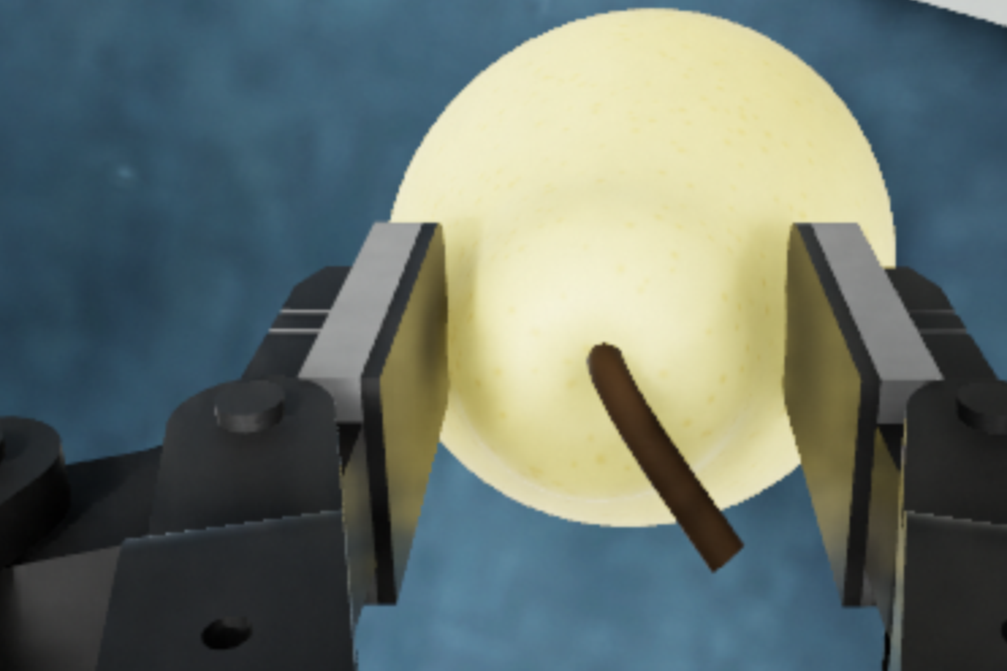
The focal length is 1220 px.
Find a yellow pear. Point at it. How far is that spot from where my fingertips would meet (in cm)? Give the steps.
Where the fingertips would meet: pixel (616, 325), depth: about 13.0 cm
Yellow pear: pixel (584, 281), depth: about 11.7 cm
Forward = object depth - fingertip depth = 11.7 - 13.0 = -1.3 cm
Right of the fingertips: about -0.3 cm
Down from the fingertips: about -0.6 cm
Distance = sqrt(forward^2 + right^2 + down^2) = sqrt((-1.3)^2 + (-0.3)^2 + (-0.6)^2) = 1.5 cm
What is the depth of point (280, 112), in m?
0.222
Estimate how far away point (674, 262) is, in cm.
11.9
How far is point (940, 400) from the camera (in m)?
0.092
